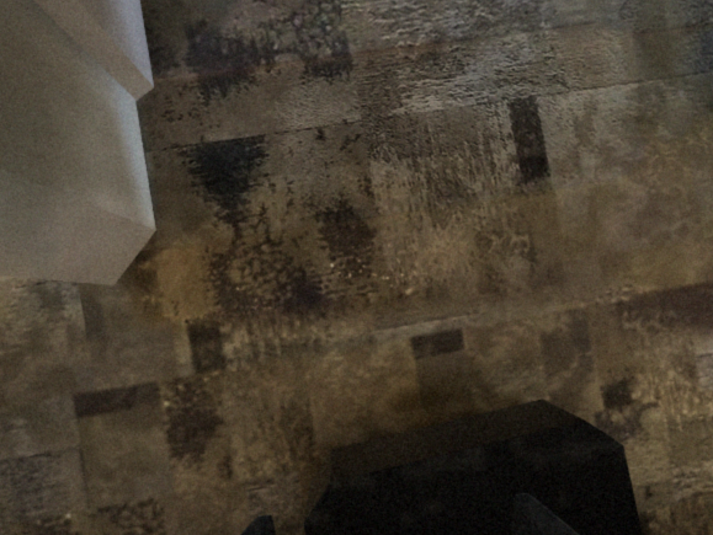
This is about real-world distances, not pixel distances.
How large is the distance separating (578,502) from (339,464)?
0.45 meters

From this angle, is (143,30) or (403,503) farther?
(143,30)

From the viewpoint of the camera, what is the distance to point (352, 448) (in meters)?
1.11

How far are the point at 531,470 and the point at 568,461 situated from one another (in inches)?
2.82

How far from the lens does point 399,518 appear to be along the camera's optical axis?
36.77 inches

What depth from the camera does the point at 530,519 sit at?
0.295 feet

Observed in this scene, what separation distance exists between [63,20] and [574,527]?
48.54 inches

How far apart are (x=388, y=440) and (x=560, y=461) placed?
0.35 metres

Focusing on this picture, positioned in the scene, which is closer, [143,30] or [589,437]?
[589,437]

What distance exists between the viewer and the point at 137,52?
3.732ft

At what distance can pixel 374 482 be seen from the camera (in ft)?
3.07

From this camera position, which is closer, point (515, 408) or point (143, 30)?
point (515, 408)

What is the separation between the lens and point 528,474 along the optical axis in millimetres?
945

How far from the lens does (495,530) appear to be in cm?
93.8

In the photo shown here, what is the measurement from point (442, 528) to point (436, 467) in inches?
4.30

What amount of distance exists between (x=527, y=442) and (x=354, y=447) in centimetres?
36.7

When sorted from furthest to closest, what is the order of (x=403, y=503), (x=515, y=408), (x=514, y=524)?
(x=515, y=408)
(x=403, y=503)
(x=514, y=524)

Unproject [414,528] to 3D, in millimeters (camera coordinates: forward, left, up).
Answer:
(934, -105, -469)

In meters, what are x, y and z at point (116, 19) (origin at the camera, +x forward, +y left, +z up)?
(1.042, 0.451, 0.469)

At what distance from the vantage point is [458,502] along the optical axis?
93.9 cm

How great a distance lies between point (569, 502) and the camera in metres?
0.94

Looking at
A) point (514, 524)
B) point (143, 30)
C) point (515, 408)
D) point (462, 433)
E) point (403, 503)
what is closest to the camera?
point (514, 524)

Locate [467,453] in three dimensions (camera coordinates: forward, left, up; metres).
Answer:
(0.944, -0.203, -0.338)
